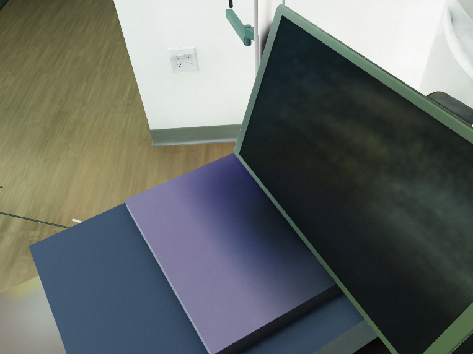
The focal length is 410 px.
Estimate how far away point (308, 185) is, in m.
0.531
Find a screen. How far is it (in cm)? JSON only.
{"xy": [379, 161], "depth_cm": 43.0}
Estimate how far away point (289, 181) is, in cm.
56.2
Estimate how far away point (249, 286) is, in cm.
52.6
